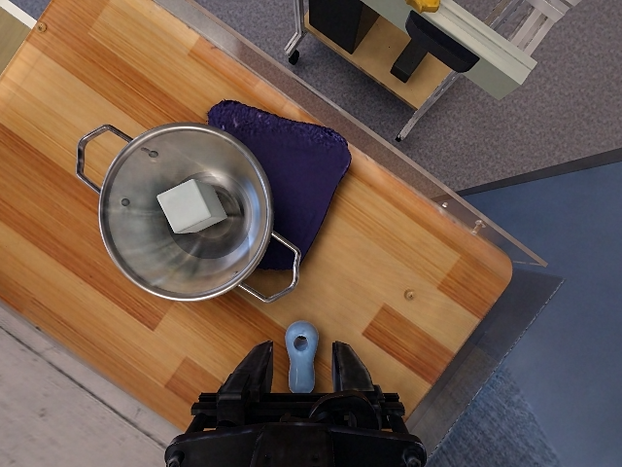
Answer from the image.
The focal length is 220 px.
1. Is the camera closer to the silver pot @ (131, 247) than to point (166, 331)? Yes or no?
yes
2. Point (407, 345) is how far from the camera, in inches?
6.4 inches, roughly.
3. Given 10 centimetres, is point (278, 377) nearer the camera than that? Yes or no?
no
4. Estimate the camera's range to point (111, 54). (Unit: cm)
It's about 16.4 centimetres away.
